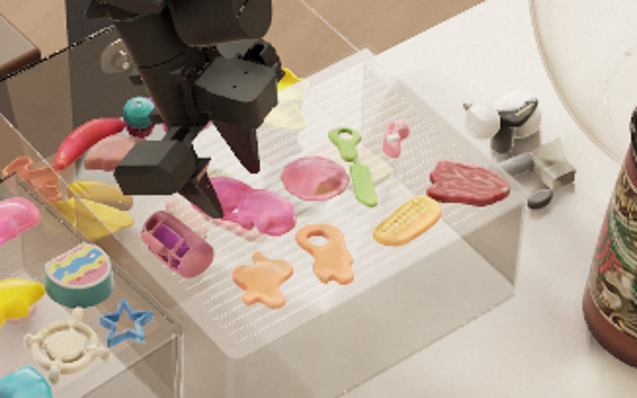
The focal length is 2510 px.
Operator: What's the distance from my viewpoint to the bright pink lumpy toy located at (280,215)? Use m.
Robot: 2.13 metres
Operator: Report the depth value at the mauve rounded cylinder located at (170,248). Use m.
Robot: 2.08 metres
Operator: What is the direct line distance between the bright pink lumpy toy located at (280,215) and the mauve rounded cylinder located at (170,248)? Use m.
Robot: 0.10 metres
Operator: Depth of the spot at (63,270) from the viewer? Use m.
Robot: 2.07 metres
Operator: At what distance from the camera does the spot at (254,293) appear? Use m.
Robot: 2.08 metres
Operator: the depth at the spot at (608,297)? Use m.
Robot: 2.18 metres
Operator: How much more depth does the spot at (434,43) have than the spot at (249,92)? Use m.
Robot: 0.46 metres
